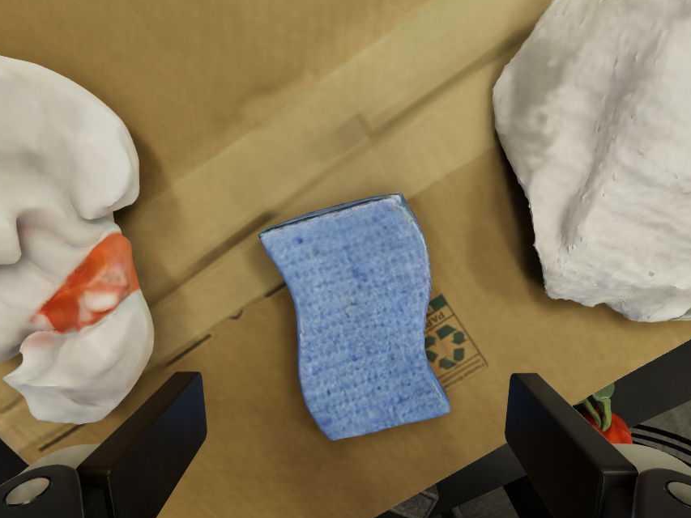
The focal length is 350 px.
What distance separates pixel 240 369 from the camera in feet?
0.607

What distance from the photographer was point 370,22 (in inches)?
6.07

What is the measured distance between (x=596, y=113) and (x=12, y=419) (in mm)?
314

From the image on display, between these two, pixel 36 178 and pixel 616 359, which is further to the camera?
pixel 616 359

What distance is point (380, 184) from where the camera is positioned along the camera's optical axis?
167 millimetres

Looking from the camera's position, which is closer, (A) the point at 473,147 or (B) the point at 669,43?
(B) the point at 669,43

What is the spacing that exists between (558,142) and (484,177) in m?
0.034

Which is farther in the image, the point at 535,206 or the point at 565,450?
the point at 535,206

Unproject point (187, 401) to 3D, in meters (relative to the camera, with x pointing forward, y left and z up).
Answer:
(0.087, 0.040, -0.036)

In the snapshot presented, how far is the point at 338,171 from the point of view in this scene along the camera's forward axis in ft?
0.545

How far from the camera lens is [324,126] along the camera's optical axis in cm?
16.3

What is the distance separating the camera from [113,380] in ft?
0.471

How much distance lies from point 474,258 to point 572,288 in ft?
0.144

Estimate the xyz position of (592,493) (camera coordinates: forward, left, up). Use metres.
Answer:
(0.060, -0.045, -0.042)

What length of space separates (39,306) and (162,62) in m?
0.112

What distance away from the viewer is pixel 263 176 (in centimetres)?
16.7

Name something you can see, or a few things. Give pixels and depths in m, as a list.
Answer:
- blue sponge (378, 246): 0.153 m

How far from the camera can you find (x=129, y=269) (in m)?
0.148
